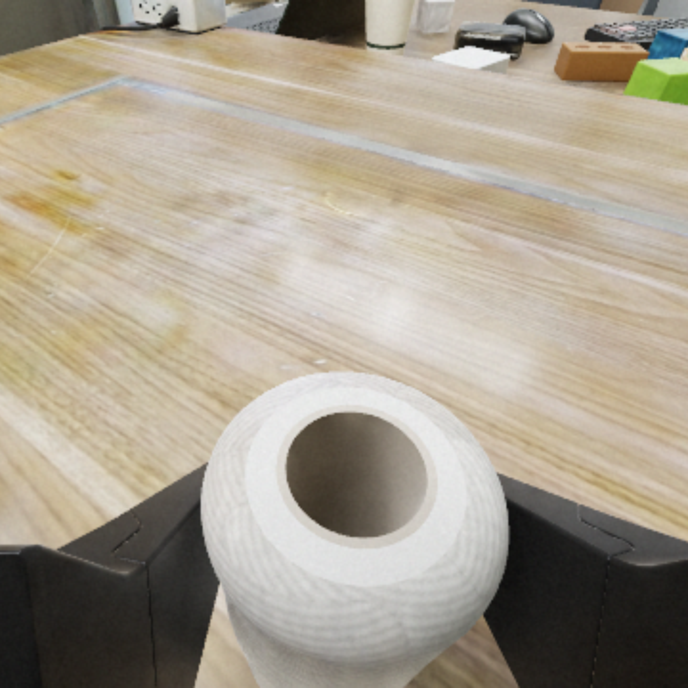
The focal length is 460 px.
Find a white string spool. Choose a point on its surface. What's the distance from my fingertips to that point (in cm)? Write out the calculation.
Where the fingertips would meet: pixel (322, 479), depth ≈ 10.8 cm
White string spool: pixel (377, 560), depth ≈ 6.1 cm
Ahead = object depth − fingertip depth = 6.1 − 10.8 = -4.7 cm
Right of the fingertips ≈ 0.4 cm
Down from the fingertips ≈ -0.3 cm
Distance = √(ahead² + right² + down²) = √((-4.7)² + 0.4² + (-0.3)²) = 4.7 cm
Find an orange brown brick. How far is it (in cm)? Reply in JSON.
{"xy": [620, 65], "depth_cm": 65.5}
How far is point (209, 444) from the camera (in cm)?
20.2
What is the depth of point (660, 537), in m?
0.061
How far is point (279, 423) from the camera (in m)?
0.078
